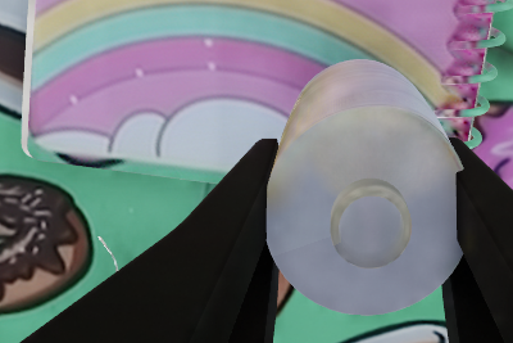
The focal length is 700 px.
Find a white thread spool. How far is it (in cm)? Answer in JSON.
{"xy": [366, 229], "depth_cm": 10.3}
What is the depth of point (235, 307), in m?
0.077
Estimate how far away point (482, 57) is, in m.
0.164
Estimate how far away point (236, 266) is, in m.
0.077
